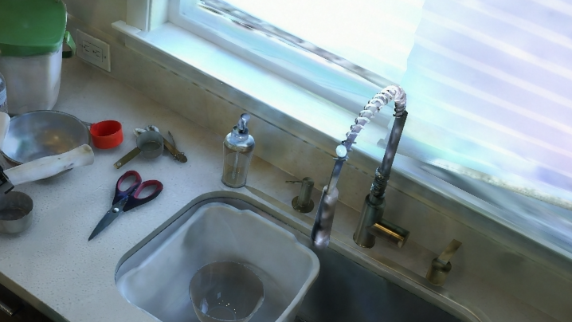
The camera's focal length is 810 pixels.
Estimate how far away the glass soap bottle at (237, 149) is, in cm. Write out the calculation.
True span ≈ 6.6 cm
Edge pixels: (223, 149), (253, 151)
Apparent span = √((253 - 223)² + (151 - 149)²) = 30 px
Distance = focal length · true span / apparent span = 810 · 6.6 / 30 = 178.2 cm
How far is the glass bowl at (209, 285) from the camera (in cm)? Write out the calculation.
True span ≈ 16.3 cm
Edge pixels: (194, 310), (259, 277)
Apparent span = √((259 - 194)² + (310 - 277)²) = 73 px
Distance = focal length · true span / apparent span = 810 · 16.3 / 73 = 180.9 cm
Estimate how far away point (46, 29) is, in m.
1.783
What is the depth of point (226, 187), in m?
1.800
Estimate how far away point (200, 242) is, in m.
1.814
